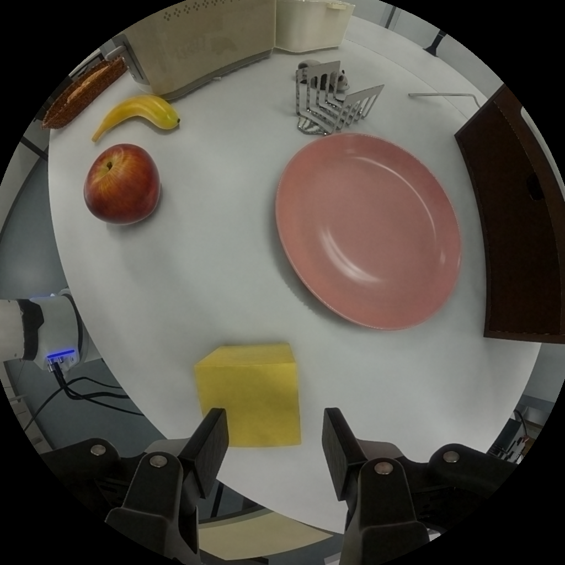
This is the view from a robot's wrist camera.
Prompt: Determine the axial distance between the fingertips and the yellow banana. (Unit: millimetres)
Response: 67 mm

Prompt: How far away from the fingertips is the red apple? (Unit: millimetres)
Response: 194 mm

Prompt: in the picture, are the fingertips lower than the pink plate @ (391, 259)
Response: yes

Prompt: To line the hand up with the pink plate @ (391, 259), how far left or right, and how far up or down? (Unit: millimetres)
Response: right by 106 mm; up by 96 mm

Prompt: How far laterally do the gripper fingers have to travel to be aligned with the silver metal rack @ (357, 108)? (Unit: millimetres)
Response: right by 88 mm

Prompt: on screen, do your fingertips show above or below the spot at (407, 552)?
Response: above

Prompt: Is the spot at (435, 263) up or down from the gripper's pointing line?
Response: up

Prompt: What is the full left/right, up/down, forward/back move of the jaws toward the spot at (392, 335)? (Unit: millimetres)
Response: right by 108 mm; up by 23 mm; forward by 94 mm

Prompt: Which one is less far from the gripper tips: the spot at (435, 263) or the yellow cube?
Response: the yellow cube

